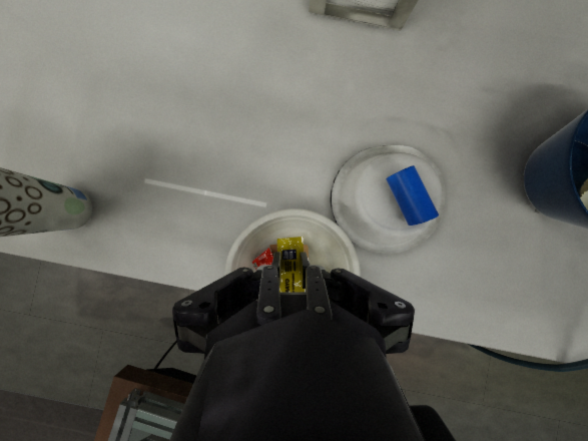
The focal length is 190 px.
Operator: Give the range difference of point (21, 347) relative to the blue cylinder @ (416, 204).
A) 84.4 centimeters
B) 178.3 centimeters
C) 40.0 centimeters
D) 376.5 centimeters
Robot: A) 84.4 centimeters
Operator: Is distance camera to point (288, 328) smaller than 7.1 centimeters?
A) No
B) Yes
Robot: B) Yes
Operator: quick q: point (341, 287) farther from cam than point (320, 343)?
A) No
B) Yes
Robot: B) Yes
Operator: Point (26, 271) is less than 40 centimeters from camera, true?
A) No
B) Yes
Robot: A) No
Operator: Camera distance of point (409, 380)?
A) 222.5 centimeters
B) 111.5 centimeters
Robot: B) 111.5 centimeters
